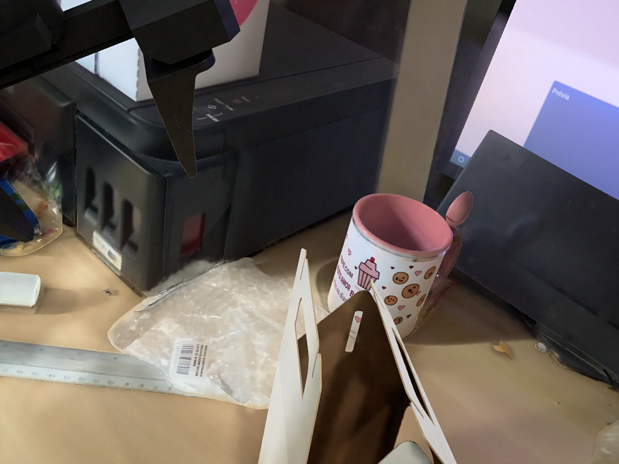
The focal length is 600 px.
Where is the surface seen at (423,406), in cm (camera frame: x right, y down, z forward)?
(6.5, 9.9, 34.3)

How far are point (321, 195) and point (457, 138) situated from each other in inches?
6.08

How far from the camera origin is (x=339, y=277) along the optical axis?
509mm

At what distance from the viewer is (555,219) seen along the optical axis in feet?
1.82

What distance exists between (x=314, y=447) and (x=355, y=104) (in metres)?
0.33

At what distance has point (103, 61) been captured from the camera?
1.507 ft

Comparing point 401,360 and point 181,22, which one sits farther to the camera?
point 401,360

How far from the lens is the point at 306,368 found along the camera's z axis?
0.36 metres

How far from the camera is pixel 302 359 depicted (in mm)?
355

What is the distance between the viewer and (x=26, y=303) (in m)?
0.46

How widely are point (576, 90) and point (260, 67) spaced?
28.6 centimetres

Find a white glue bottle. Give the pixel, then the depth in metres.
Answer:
(21,283), 0.460 metres

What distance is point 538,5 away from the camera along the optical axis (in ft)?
1.76

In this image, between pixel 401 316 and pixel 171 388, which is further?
pixel 401 316

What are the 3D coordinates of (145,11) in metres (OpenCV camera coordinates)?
(-0.062, -0.083, 0.226)

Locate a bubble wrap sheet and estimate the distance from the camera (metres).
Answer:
(202,351), 0.458 metres

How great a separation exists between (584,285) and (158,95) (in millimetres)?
439

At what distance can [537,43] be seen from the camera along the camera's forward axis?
0.55 metres

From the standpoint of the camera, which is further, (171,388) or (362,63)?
(362,63)
